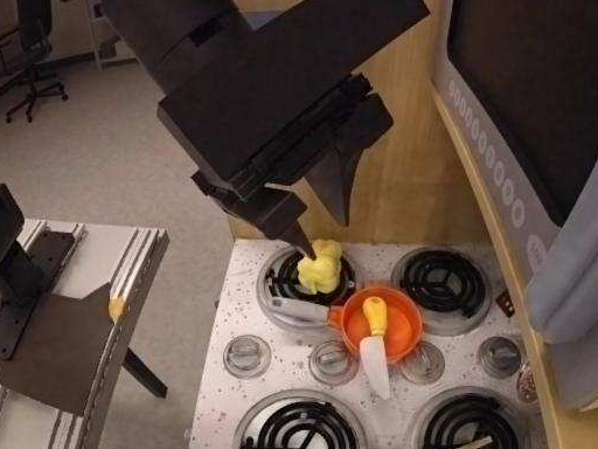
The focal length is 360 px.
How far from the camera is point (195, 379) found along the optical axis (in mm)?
961

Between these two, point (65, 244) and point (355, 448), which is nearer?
point (355, 448)

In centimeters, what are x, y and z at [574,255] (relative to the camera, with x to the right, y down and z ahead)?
(7.0, 0.9, 7.4)

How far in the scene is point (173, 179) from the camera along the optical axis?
5.368 ft

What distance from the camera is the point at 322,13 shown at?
9.0 centimetres

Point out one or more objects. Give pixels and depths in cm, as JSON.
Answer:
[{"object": "yellow bell pepper", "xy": [327, 280], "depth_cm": 39.4}, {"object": "knife", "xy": [377, 356], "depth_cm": 33.9}, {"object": "stove knob", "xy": [419, 356], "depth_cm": 35.1}]

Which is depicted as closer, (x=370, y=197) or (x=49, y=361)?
(x=49, y=361)

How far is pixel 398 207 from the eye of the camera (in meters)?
0.44

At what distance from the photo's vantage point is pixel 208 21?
144mm

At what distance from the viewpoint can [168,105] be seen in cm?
8.0

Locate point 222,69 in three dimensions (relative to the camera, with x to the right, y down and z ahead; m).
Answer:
(-0.020, -0.038, 0.083)

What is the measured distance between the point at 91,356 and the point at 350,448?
0.891 ft

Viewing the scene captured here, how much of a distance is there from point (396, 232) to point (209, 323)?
0.81m

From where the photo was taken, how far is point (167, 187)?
1.59 m

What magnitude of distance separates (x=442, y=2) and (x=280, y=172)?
0.25 m

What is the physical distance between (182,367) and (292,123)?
1.01m

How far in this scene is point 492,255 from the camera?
18.21 inches

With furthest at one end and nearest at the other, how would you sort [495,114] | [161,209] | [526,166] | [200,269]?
[161,209], [200,269], [495,114], [526,166]
